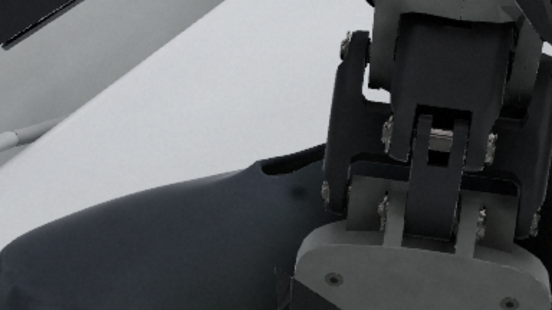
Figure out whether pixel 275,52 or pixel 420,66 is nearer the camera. Between pixel 275,52 and pixel 420,66, the nearer to the camera turns out to be pixel 420,66.
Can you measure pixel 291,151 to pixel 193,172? The actual distance between pixel 291,151 and pixel 193,172 is close to 37 mm.
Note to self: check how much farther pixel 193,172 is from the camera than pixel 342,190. Taking pixel 342,190 as the reference, pixel 193,172 is farther away by 234 mm.
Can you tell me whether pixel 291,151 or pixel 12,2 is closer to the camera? When pixel 291,151 and pixel 12,2 are compared by distance to the camera, the closer is pixel 12,2.
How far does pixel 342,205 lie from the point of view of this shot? The camera is separated from pixel 342,205 by 367 mm.
